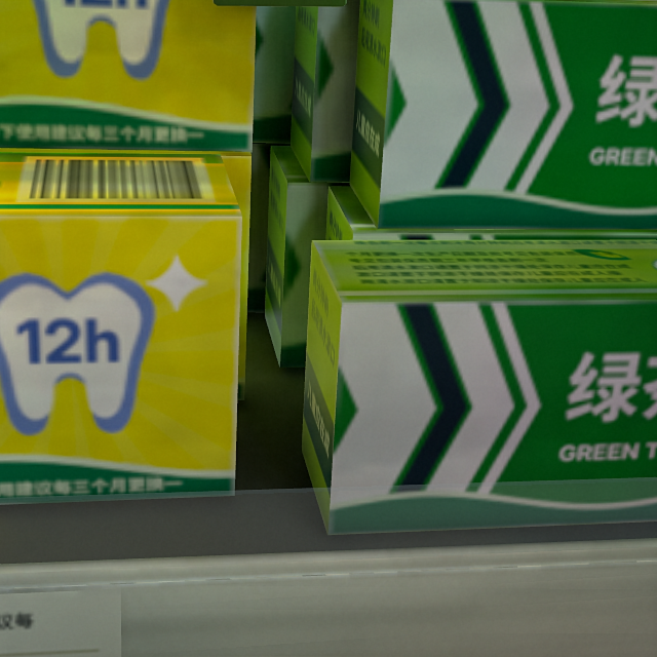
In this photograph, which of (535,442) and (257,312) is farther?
(257,312)

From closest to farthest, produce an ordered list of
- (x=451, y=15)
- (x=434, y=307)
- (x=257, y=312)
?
1. (x=434, y=307)
2. (x=451, y=15)
3. (x=257, y=312)

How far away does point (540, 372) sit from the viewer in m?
0.214

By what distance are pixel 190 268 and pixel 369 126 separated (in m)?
0.056

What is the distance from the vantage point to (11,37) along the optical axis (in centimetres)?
23.4

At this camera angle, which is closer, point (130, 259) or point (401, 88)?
point (130, 259)

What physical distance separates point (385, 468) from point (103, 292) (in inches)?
2.24

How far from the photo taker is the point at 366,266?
0.220 metres

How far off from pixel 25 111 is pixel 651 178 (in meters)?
0.122

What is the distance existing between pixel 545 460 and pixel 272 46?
12.5cm

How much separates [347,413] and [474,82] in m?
0.068

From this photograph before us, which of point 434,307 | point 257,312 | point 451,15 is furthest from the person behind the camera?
point 257,312

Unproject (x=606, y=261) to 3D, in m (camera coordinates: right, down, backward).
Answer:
(0.051, -0.012, -0.230)

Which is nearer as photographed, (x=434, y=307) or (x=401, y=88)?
(x=434, y=307)

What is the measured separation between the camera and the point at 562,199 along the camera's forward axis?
0.243 metres

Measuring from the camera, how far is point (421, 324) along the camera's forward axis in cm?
20.7

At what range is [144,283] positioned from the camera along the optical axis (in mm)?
212

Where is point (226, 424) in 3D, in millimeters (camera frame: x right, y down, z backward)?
(-18, 17, -224)

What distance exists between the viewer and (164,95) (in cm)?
24.3

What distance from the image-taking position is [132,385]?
0.219 metres

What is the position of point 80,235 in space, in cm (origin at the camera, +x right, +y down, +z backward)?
(-4.1, -1.5, -20.7)

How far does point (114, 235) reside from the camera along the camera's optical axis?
208mm

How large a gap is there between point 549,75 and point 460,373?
0.062m
